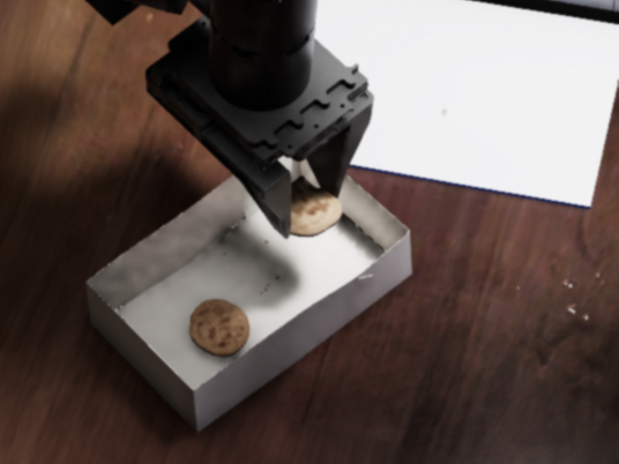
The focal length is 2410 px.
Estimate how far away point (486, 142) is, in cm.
151.9
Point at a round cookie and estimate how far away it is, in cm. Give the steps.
Pixel: (222, 329)
Endpoints: (189, 327), (249, 327)
Size in pixels = 249 - 189 = 60 px
True size ≈ 3.6 cm
Distance from the camera = focal length · true size / size in pixels = 2410 · 3.6 / 60 = 144.6 cm
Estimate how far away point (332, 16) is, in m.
1.581
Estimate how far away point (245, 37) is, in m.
1.270
